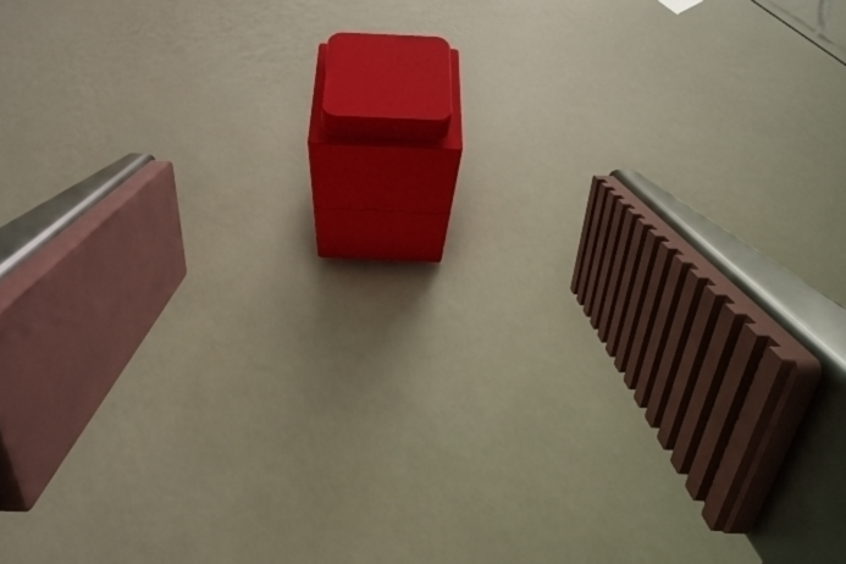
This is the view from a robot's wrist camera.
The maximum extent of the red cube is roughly 5 cm.
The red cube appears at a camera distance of 13 cm.
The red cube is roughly 3 cm across.
